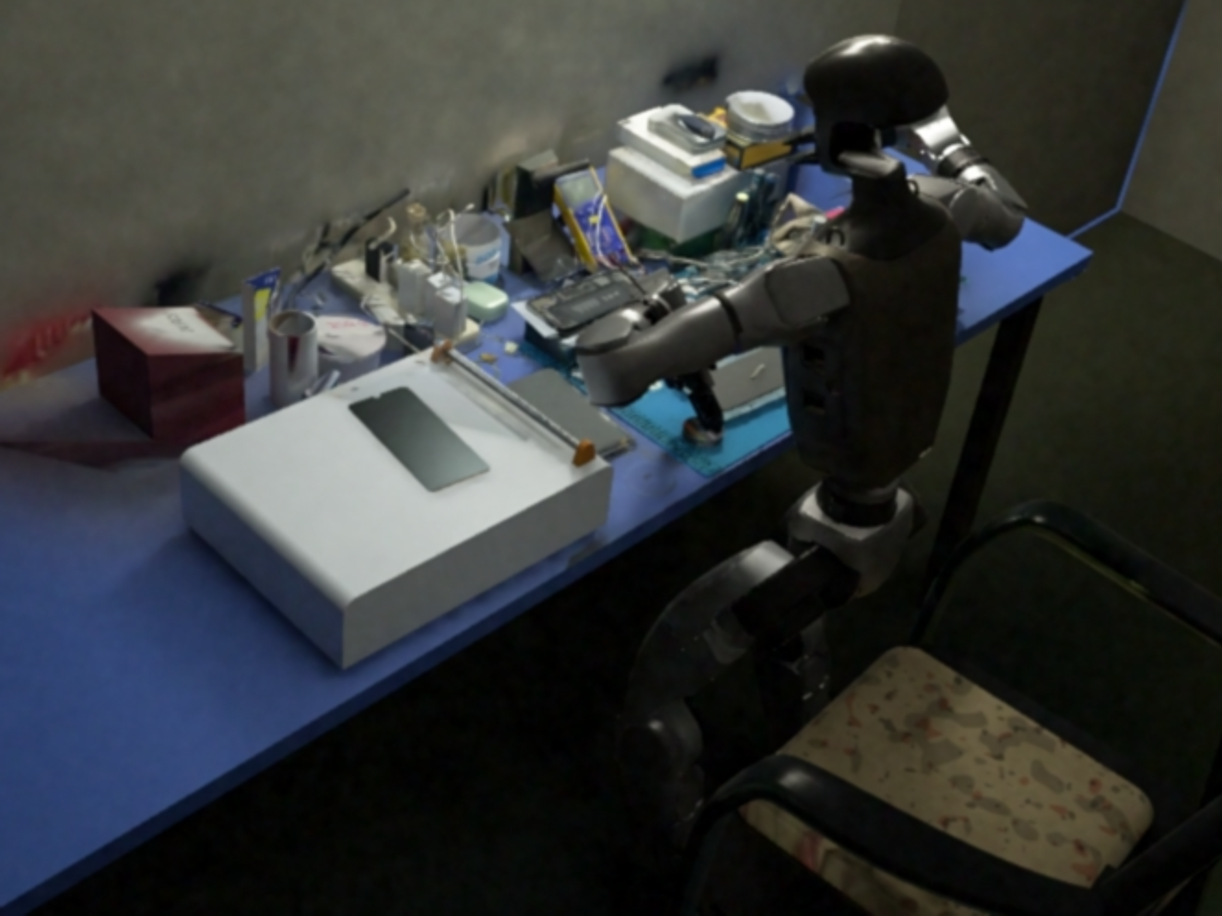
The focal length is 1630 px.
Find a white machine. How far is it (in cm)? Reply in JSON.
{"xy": [413, 555], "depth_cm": 152.7}
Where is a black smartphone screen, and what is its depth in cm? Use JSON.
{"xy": [404, 419], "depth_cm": 168.6}
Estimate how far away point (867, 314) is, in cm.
163.4
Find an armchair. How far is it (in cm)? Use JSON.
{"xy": [994, 787], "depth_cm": 190.3}
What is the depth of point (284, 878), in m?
2.211
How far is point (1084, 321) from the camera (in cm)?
367.3
